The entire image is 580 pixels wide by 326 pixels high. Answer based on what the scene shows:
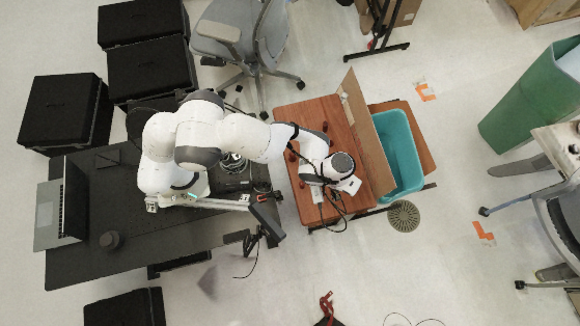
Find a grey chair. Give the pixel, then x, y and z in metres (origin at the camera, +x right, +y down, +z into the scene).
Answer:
(573, 242), at (1.446, 0.404, 1.545)

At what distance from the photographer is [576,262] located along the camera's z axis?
153.2 centimetres

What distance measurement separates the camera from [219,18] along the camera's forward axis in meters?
1.973

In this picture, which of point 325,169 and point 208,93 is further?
point 325,169

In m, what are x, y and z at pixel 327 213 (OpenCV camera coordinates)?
(0.165, 0.219, 1.360)

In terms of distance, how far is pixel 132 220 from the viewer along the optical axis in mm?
1384

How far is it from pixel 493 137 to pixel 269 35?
5.533ft

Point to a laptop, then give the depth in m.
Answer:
(70, 216), 1.246 m

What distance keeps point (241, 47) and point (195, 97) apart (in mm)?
1252

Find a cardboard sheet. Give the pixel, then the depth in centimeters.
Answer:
(371, 148), 135.9 centimeters

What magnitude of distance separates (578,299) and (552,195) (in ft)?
2.500

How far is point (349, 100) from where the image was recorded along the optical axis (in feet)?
4.888

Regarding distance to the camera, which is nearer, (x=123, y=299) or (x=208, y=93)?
(x=208, y=93)

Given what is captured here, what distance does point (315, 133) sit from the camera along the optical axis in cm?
101.3

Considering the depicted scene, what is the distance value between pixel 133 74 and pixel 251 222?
5.016ft

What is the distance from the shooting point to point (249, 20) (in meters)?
1.969

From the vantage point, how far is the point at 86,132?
2.086 metres

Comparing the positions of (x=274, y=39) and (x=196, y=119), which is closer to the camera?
(x=196, y=119)

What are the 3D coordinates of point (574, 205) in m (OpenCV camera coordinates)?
(1.397, 0.205, 1.481)

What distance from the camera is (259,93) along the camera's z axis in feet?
7.473
